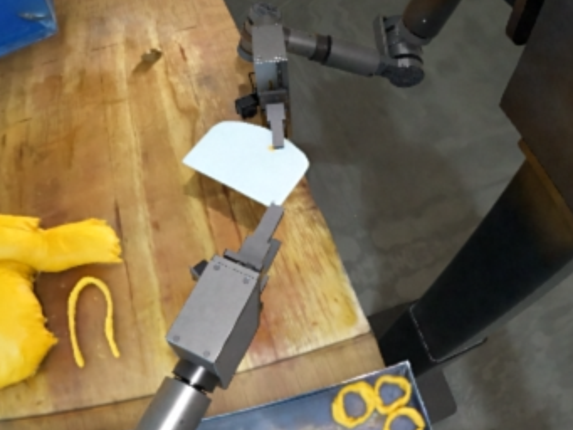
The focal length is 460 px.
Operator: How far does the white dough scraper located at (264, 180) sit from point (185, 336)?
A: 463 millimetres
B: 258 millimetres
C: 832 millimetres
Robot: B: 258 millimetres
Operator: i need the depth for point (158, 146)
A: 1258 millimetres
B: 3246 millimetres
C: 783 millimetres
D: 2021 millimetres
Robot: C: 783 millimetres
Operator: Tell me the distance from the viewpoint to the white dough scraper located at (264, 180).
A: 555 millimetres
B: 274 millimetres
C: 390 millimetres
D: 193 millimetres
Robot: A: 555 millimetres
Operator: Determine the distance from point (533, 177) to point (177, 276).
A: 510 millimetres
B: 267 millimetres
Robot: A: 510 millimetres
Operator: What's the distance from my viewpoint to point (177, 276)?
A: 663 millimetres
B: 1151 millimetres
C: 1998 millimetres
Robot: A: 663 millimetres
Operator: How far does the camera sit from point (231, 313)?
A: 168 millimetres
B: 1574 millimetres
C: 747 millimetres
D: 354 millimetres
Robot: D: 354 millimetres
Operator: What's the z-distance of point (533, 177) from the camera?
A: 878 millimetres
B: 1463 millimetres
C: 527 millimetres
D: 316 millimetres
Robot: C: 527 millimetres
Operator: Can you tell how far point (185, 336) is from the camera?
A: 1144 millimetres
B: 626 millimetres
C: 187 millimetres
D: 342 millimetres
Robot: D: 342 millimetres
